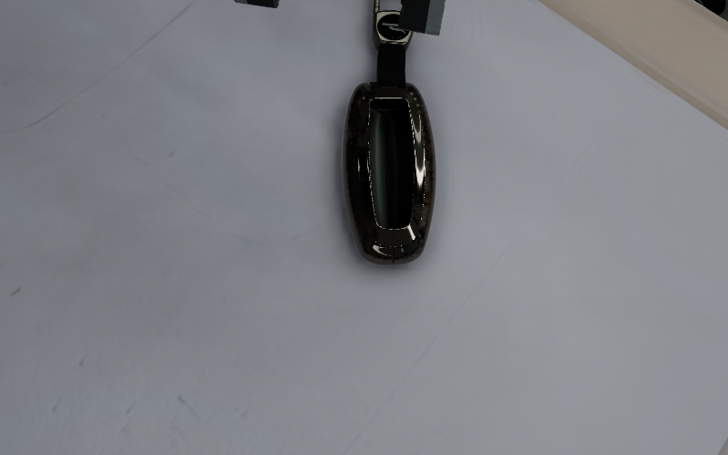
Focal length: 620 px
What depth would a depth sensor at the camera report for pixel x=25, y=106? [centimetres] 30.3
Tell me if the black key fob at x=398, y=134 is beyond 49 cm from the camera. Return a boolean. false
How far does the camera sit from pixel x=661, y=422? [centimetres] 25.3
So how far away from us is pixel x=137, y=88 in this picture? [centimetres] 30.9
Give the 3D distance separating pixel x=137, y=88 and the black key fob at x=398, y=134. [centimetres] 12.8
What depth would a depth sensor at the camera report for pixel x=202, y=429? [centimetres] 24.9
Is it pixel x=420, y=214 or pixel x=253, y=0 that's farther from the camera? pixel x=420, y=214
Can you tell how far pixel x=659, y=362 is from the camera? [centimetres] 26.2
